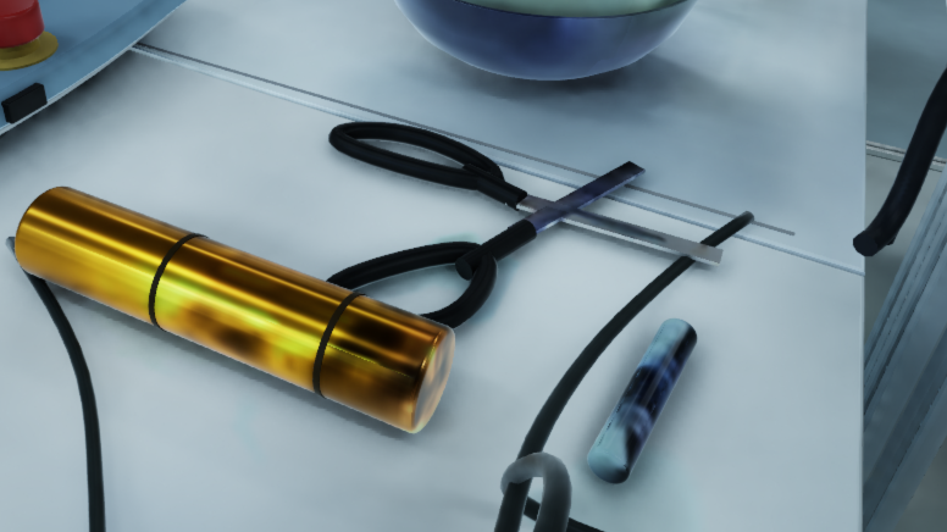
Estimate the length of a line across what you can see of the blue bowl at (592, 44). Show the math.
True size ≈ 14.0 cm
Edge pixels: (394, 1), (678, 28)
Size in pixels = √((678 - 394)² + (28 - 1)²) = 285 px
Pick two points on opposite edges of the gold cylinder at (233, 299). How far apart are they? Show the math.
True size ≈ 3.4 cm
Edge pixels: (213, 351), (252, 253)
Size in pixels = √((252 - 213)² + (351 - 253)²) = 105 px
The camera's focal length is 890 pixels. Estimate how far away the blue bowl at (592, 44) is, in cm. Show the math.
Depth = focal length · true size / size in pixels = 890 · 14.0 / 285 = 43.7 cm
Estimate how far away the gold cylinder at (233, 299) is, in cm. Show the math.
Depth = focal length · true size / size in pixels = 890 · 3.4 / 105 = 28.8 cm
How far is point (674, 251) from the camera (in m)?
0.35
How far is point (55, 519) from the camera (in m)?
0.25
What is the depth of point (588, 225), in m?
0.36
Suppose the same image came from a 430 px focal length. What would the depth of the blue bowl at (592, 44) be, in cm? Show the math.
Depth = focal length · true size / size in pixels = 430 · 14.0 / 285 = 21.1 cm
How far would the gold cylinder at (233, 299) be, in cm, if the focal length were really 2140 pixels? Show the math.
Depth = focal length · true size / size in pixels = 2140 · 3.4 / 105 = 69.3 cm
